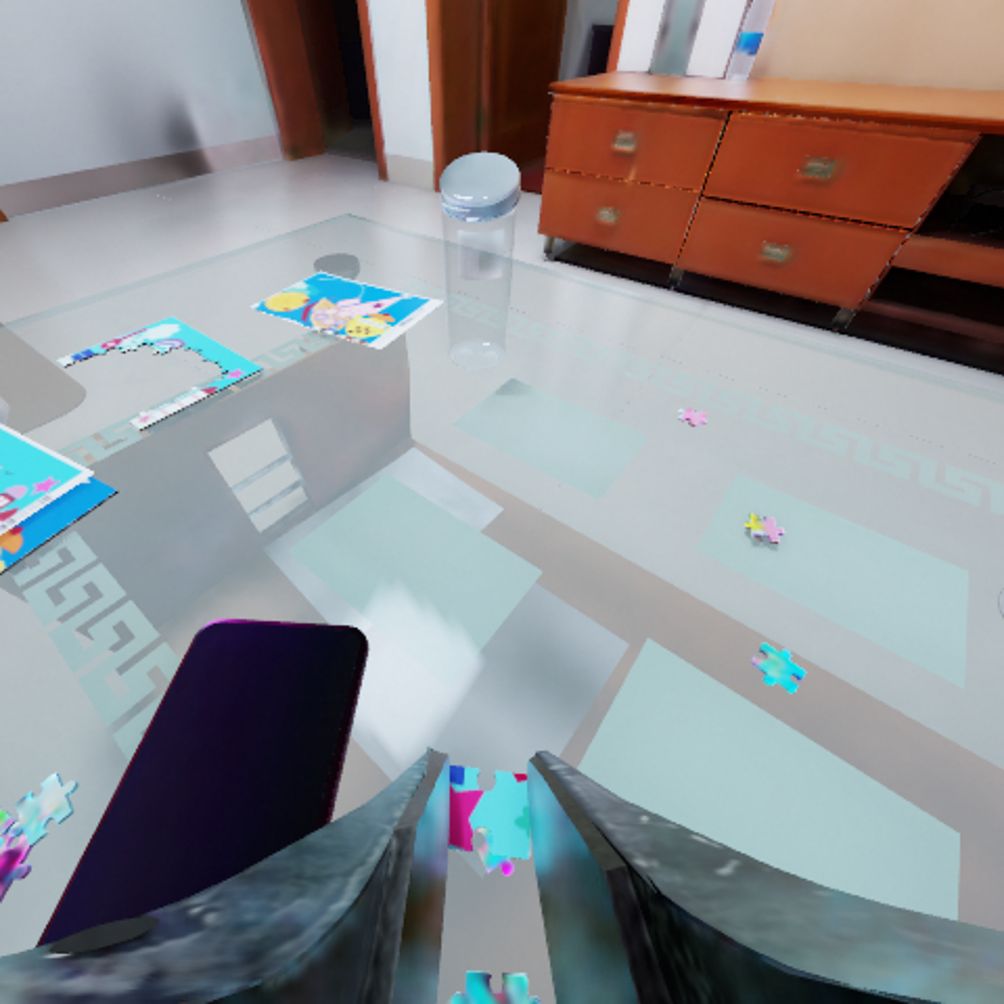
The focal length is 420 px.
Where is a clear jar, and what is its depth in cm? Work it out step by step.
Pixel: (490, 258)
Endpoints: (473, 369), (478, 215)
Apparent span = √((478 − 473)² + (369 − 215)²) = 154 px
Real span ≈ 10.8 cm
Distance from the camera = focal length × real span ÷ apparent span = 420 × 10.8 ÷ 154 = 29.5 cm
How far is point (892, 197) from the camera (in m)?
1.016
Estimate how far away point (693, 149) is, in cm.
117.5
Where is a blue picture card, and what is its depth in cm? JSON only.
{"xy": [375, 316], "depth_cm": 42.0}
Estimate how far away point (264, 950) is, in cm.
2.4
